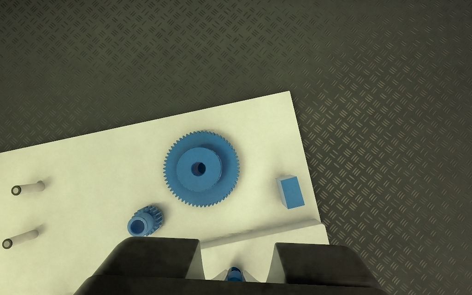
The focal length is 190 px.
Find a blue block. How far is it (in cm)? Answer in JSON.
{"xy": [291, 201], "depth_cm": 13.4}
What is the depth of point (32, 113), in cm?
17.7
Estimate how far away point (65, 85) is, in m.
0.178
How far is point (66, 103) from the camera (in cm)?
17.7
